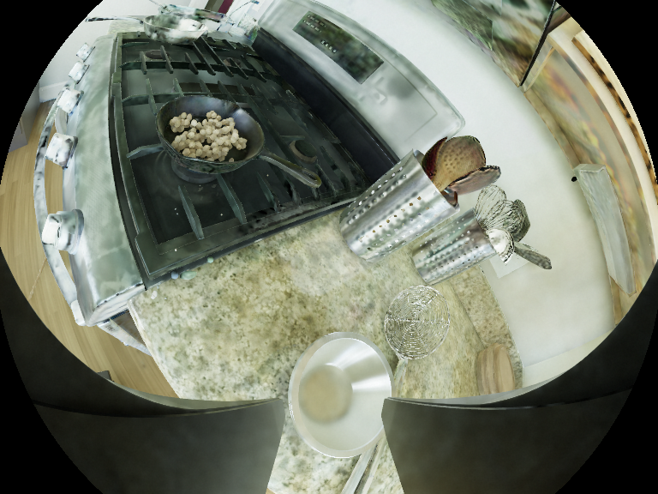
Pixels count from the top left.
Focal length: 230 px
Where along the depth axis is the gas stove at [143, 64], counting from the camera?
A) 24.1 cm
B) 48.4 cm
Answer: A
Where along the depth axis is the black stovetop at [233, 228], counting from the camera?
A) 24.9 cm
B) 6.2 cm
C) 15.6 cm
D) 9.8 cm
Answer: A
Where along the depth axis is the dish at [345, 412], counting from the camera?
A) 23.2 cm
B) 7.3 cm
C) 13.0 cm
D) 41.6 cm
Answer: A
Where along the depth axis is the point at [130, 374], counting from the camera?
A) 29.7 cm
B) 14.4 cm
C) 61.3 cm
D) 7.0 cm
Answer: C
